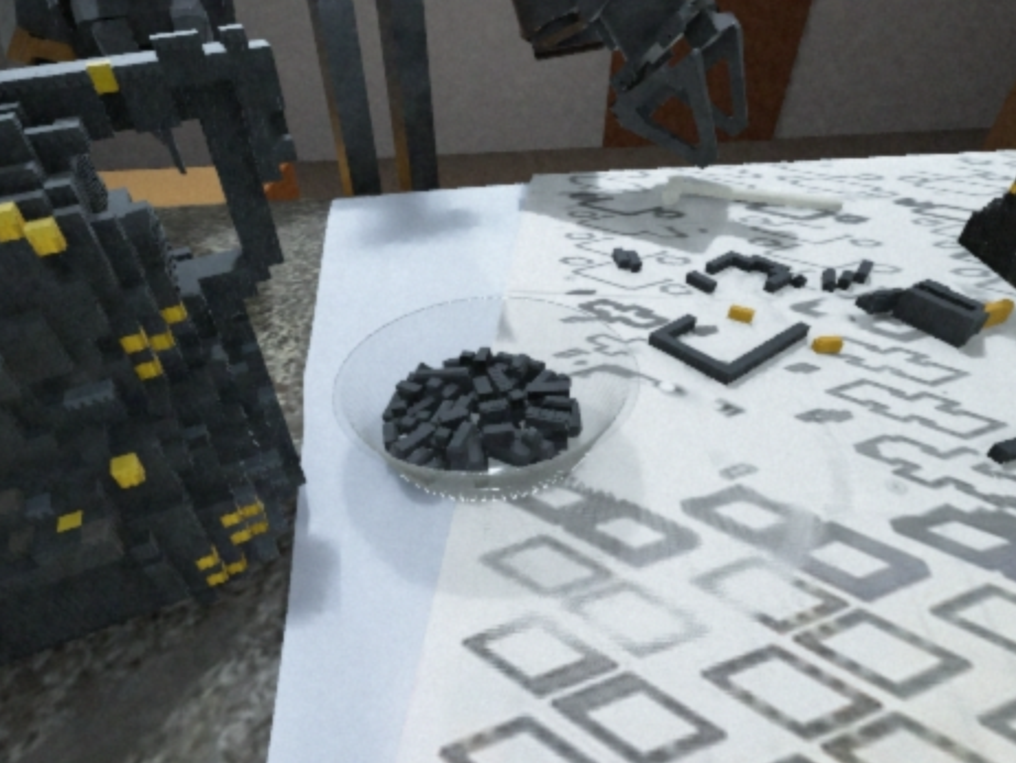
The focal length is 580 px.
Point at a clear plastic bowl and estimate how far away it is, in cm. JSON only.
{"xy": [390, 361], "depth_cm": 32.3}
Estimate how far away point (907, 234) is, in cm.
45.4
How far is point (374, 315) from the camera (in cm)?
41.2
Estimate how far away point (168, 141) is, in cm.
35.2
